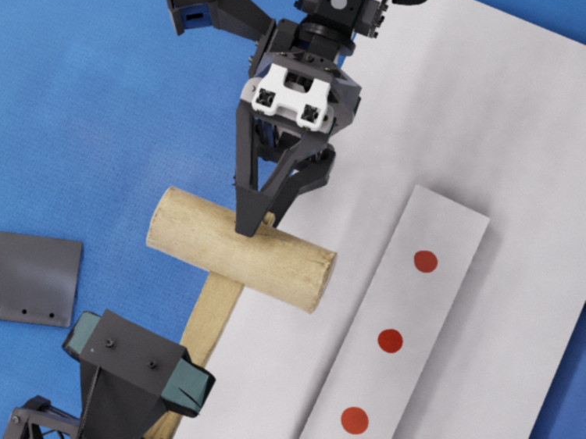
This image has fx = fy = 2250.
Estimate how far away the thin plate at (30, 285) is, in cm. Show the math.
Physical size ≈ 6.3 cm
Opposite edges: (26, 323), (38, 235)
Apparent size = √((38 − 26)² + (323 − 235)²) = 89 px
Distance = focal length × physical size ÷ apparent size = 2250 × 6.3 ÷ 89 = 159.3 cm
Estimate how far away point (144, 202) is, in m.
1.602
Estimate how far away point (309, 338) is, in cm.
155.6
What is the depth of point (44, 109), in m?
1.623
